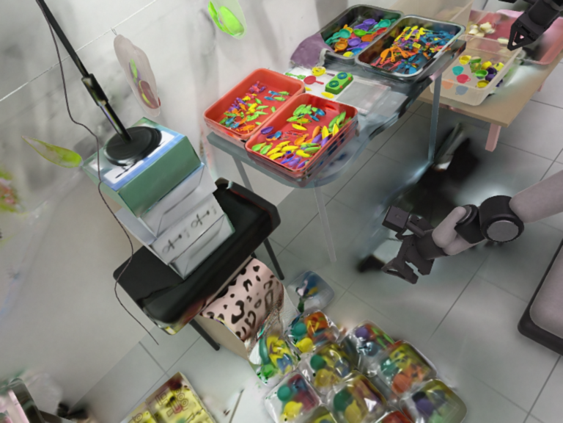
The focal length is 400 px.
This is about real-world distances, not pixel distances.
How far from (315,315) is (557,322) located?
660 millimetres

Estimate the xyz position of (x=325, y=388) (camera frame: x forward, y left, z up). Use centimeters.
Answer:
(118.0, -12.7, -51.7)

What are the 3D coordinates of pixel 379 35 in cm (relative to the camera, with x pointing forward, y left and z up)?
(129.9, -31.5, 56.5)

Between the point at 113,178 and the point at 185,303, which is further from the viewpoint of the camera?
the point at 185,303

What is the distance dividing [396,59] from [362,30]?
0.21 meters

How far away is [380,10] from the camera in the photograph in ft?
4.57

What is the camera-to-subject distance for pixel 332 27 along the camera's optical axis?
55.84 inches

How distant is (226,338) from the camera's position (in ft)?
3.79

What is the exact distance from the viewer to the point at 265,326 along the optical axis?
120.9cm

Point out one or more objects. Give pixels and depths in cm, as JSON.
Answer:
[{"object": "cardboard box", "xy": [145, 184], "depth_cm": 84.9}, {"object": "red tray", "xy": [287, 81], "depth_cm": 121.6}, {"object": "packed toy bag", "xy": [412, 369], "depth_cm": 115.0}, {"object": "black stool", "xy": [254, 217], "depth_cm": 113.3}]

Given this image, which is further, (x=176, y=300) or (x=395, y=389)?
(x=395, y=389)

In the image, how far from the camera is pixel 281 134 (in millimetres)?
1113

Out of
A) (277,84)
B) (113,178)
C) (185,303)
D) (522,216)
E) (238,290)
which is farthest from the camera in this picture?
(277,84)

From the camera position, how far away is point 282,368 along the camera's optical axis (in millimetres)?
1235

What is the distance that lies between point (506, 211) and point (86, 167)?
0.84 m

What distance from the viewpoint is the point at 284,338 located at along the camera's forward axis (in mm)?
1314

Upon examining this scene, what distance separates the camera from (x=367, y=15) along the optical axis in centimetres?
143.3

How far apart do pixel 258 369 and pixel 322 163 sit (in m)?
0.68
